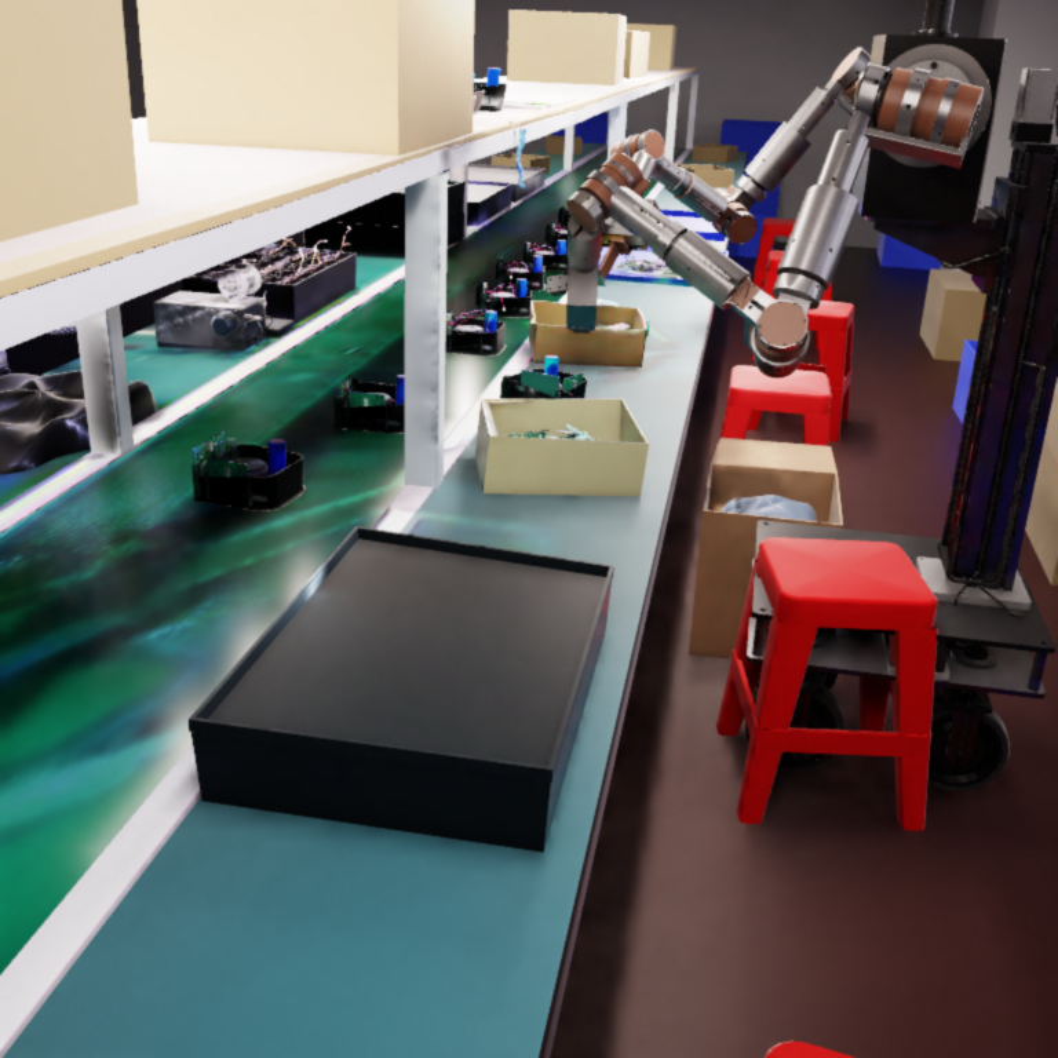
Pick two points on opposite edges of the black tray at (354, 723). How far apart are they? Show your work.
True size ≈ 29.7 cm
Edges: (241, 658), (583, 709)
Apparent size = √((583 - 241)² + (709 - 658)²) = 346 px
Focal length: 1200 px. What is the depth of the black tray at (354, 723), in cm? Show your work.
Distance from the camera = focal length · true size / apparent size = 1200 · 29.7 / 346 = 103.0 cm
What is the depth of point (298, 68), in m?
1.343
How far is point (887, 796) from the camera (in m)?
2.322
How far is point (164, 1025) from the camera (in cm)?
74.2
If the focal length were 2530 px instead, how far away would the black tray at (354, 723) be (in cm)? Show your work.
Distance from the camera = focal length · true size / apparent size = 2530 · 29.7 / 346 = 217.2 cm
